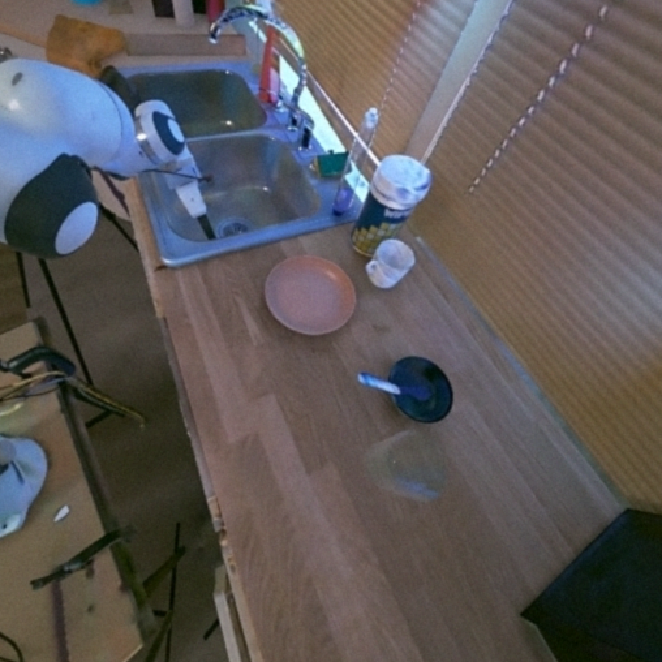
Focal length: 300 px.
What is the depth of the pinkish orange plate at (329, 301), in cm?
65.7
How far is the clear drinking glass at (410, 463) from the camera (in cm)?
47.0
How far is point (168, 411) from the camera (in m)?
1.43
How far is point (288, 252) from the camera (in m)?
0.72
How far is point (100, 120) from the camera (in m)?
0.37
